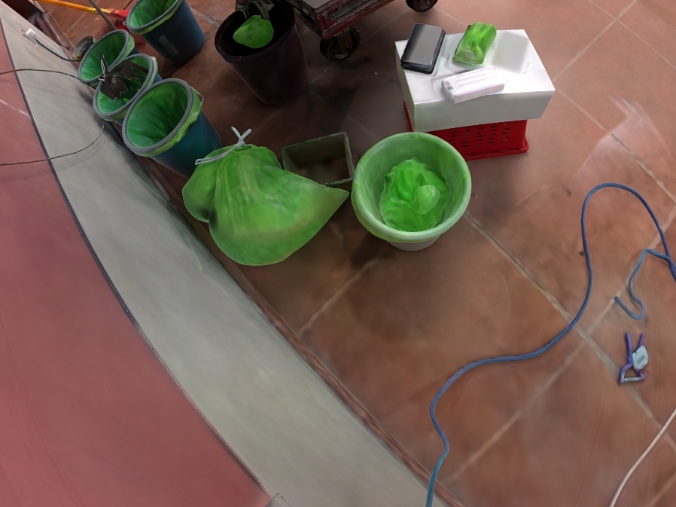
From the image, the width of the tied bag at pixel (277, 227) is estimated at two hundred eighty-four millimetres.
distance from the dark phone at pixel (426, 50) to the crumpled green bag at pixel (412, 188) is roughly three hundred forty-six millimetres
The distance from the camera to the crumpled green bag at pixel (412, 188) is nine hundred eleven millimetres.
